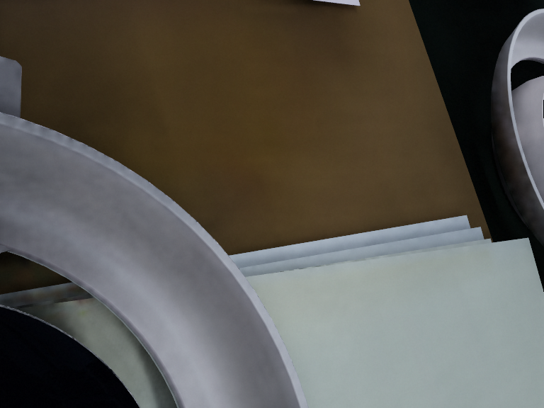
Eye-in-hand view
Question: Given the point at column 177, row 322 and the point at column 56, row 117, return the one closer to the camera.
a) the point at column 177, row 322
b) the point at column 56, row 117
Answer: a)

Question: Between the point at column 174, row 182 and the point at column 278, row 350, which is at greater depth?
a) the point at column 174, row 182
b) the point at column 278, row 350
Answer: a)

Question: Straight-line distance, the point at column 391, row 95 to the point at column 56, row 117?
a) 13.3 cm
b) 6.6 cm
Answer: a)

